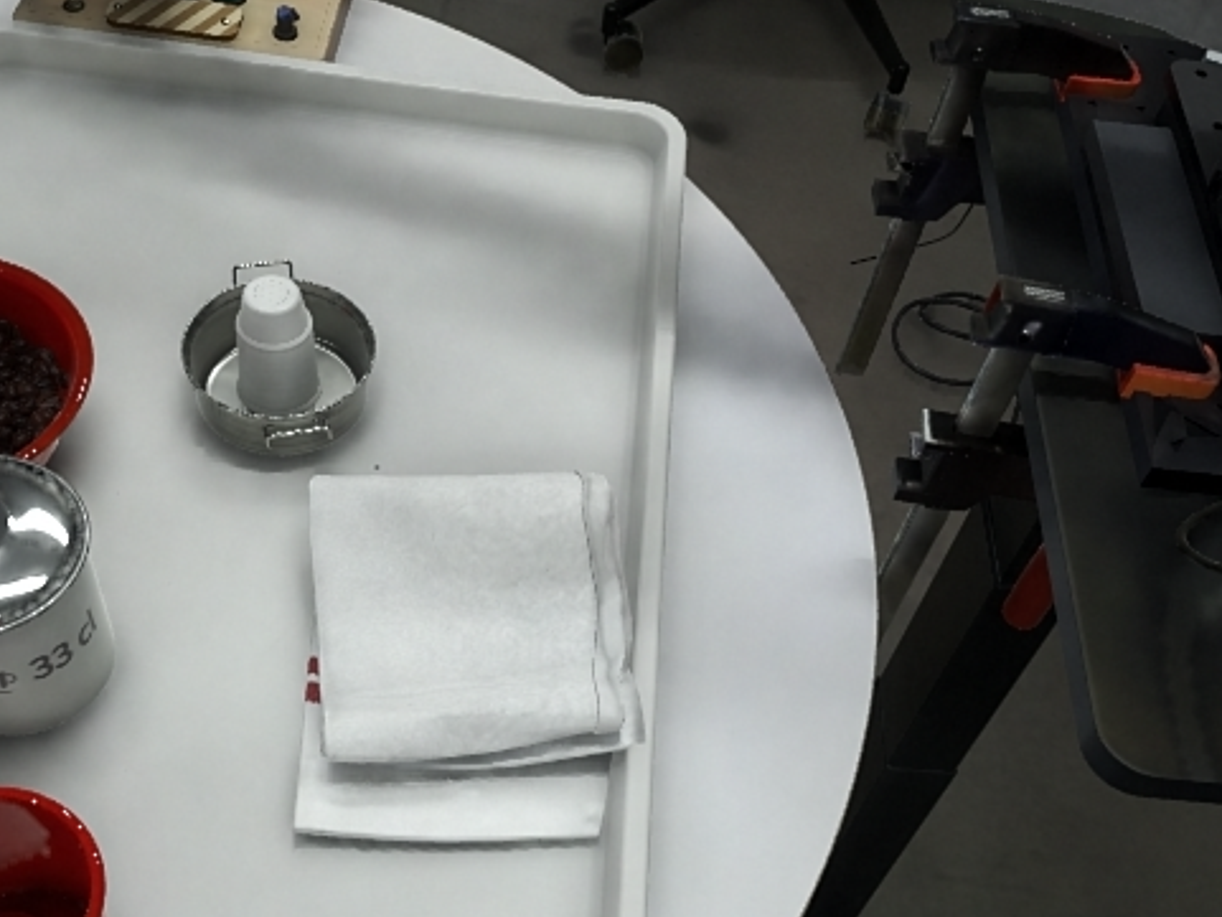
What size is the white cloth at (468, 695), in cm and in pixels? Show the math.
Actual size ≈ 16.8 cm
Edges: (468, 475), (468, 840)
Size in the image = 840 − 475 = 365 px
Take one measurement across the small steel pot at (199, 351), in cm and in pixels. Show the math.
Actual size ≈ 10.2 cm
Edges: (195, 311), (360, 415)
Size in the image = √((360 − 195)² + (415 − 311)²) = 195 px
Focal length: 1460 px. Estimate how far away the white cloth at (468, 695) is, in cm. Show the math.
Depth = focal length × actual size / size in the image = 1460 × 16.8 / 365 = 67.2 cm
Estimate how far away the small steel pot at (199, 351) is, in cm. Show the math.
Depth = focal length × actual size / size in the image = 1460 × 10.2 / 195 = 76.4 cm
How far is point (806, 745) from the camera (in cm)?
69.8
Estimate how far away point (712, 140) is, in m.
2.099
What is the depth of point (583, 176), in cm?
90.7
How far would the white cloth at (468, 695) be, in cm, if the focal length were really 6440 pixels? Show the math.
Depth = focal length × actual size / size in the image = 6440 × 16.8 / 365 = 296.4 cm
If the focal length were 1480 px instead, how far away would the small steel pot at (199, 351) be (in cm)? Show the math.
Depth = focal length × actual size / size in the image = 1480 × 10.2 / 195 = 77.4 cm
